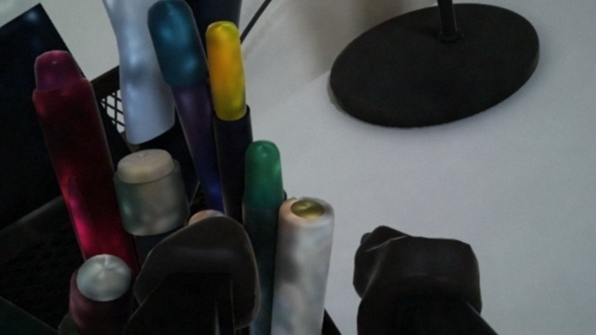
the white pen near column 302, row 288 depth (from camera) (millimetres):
86
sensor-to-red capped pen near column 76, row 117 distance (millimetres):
85
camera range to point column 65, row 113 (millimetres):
84
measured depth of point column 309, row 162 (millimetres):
294
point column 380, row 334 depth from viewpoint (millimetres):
80
